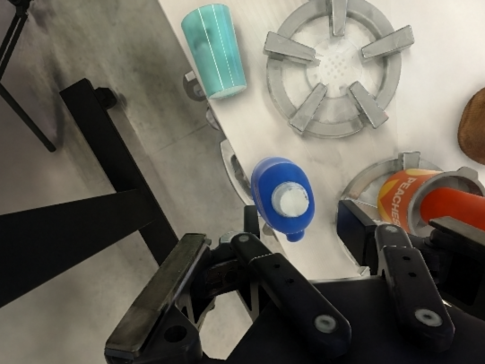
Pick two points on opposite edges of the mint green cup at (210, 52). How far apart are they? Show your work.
True span ~ 4.1 cm
Edge pixels: (193, 59), (236, 43)
Apparent span = sqrt((236 - 193)**2 + (59 - 43)**2) = 46 px
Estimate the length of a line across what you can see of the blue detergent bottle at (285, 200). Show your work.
True span ~ 7.7 cm
Edge pixels: (264, 158), (303, 236)
Apparent span = sqrt((303 - 264)**2 + (236 - 158)**2) = 87 px
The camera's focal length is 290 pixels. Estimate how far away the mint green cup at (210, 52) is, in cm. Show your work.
Distance = focal length * true span / apparent span = 290 * 4.1 / 46 = 25.8 cm
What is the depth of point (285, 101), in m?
0.288
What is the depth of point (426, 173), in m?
0.246
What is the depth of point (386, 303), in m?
0.087
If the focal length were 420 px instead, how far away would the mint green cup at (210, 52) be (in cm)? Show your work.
Distance = focal length * true span / apparent span = 420 * 4.1 / 46 = 37.4 cm
